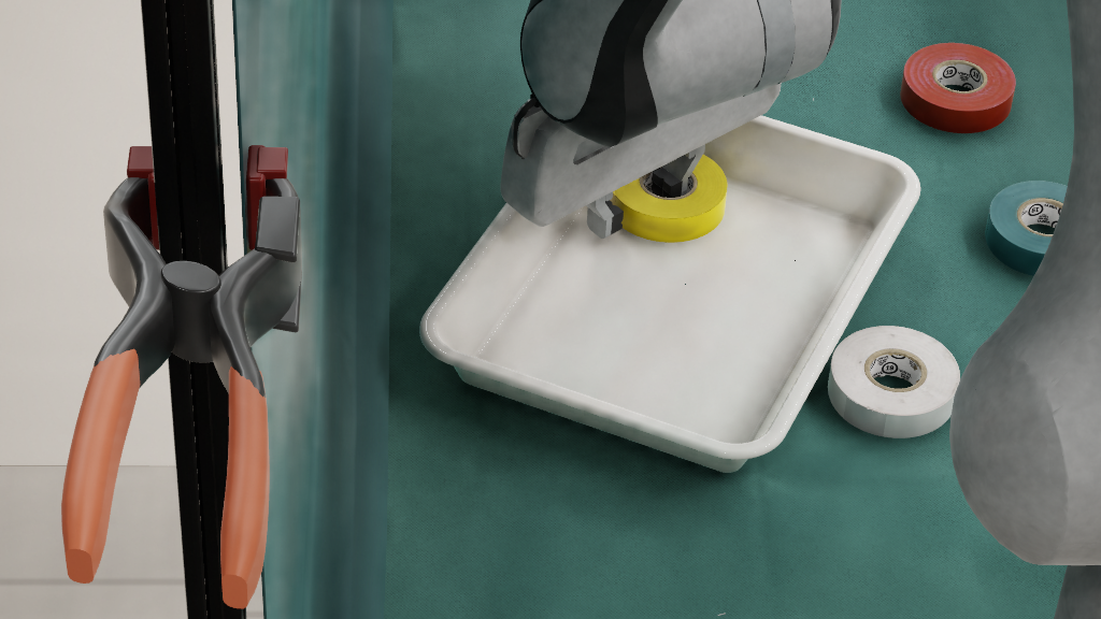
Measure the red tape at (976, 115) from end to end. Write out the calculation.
Actual span ≈ 7.4 cm
Endpoints: (902, 78), (1012, 97)
Span in pixels = √((1012 − 902)² + (97 − 78)²) = 112 px
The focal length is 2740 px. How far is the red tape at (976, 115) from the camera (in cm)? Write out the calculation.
Depth = focal length × actual span ÷ span in pixels = 2740 × 7.4 ÷ 112 = 181.0 cm
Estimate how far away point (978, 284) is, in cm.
170.5
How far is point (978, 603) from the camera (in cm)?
151.0
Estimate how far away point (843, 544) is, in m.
1.538
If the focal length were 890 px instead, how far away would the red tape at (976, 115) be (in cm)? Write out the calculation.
Depth = focal length × actual span ÷ span in pixels = 890 × 7.4 ÷ 112 = 58.8 cm
